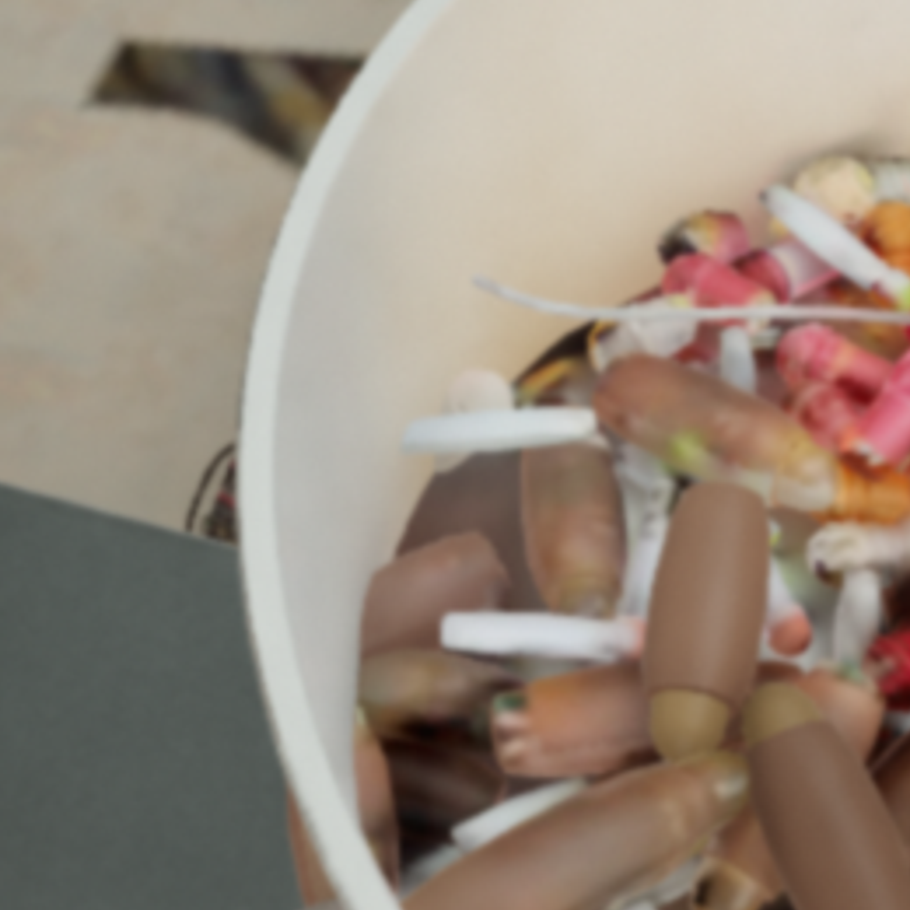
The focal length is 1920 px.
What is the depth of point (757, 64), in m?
0.255
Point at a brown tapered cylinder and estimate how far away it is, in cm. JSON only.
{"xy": [568, 880], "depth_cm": 20.9}
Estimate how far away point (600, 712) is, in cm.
23.0
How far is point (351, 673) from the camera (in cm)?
23.9
